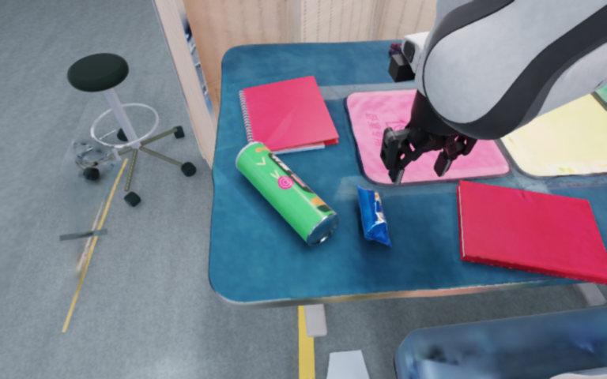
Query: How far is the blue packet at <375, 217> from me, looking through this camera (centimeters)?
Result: 56.4 cm
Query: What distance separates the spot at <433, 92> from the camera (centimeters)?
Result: 27.3 cm
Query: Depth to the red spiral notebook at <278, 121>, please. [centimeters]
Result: 75.5 cm
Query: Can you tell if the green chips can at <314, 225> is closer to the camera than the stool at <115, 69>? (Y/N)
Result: Y
